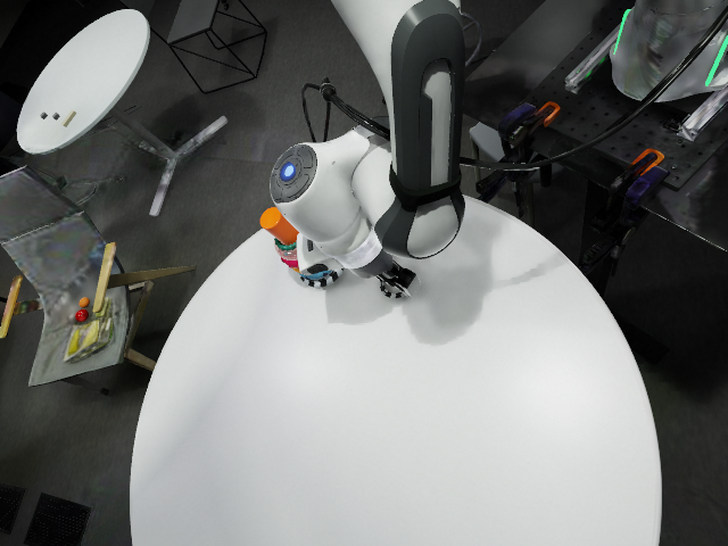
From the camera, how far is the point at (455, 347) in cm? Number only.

67.9

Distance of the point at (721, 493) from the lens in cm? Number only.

127.6

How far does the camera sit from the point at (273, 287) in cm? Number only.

87.3

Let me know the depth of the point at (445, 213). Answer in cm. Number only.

42.4

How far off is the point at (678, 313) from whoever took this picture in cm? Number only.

149.6

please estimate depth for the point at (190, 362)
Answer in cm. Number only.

88.2

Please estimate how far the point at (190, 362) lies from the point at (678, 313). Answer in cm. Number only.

160.1

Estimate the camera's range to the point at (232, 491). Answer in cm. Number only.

73.2

